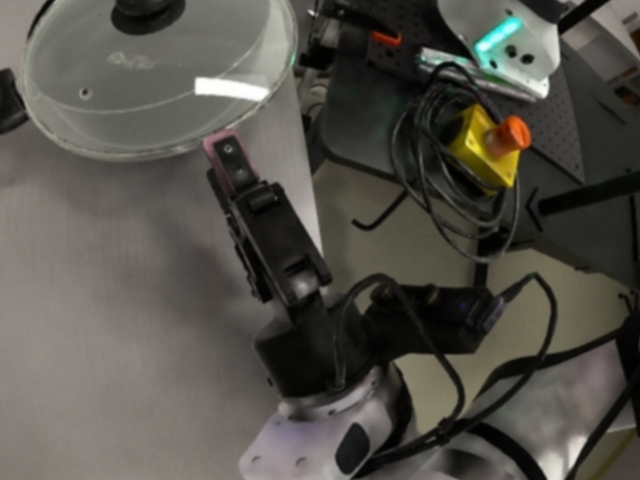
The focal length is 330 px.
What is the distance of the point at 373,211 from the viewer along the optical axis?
1.40 meters

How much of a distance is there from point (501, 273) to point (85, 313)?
1.79 m

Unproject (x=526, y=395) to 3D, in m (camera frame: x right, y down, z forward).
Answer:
(0.135, 0.097, 0.168)

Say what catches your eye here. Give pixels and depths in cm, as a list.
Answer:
- glass lid (207, 25): 20.2 cm

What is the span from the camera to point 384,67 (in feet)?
1.19

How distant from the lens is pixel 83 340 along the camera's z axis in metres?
0.26

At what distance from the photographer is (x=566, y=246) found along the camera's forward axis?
44.1 cm

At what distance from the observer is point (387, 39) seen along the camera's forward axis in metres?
0.36

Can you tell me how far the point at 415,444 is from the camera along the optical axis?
15.0cm

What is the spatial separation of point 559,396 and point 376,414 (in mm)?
119

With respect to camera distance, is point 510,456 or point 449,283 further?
point 449,283

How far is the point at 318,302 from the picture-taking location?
181 mm

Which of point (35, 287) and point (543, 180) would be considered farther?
point (543, 180)

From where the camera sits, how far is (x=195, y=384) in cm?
28.9

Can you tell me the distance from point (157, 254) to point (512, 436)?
326 millimetres

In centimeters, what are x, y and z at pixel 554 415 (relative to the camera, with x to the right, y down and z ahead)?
(14.7, 10.5, 14.9)

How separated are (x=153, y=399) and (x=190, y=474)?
0.10 meters

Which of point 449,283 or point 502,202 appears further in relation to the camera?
point 449,283
